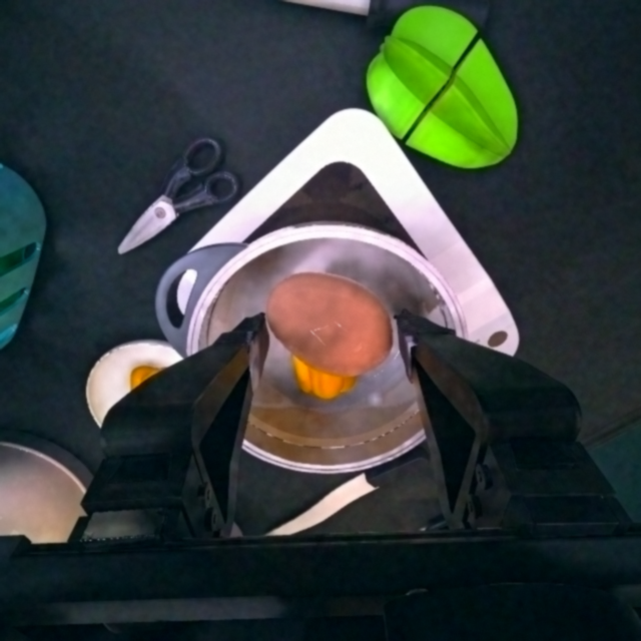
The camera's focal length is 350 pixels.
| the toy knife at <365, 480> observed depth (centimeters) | 28.3 |
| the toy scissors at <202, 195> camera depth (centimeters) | 20.0 |
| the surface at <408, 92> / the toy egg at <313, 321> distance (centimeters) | 11.8 |
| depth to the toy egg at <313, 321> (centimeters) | 13.0 |
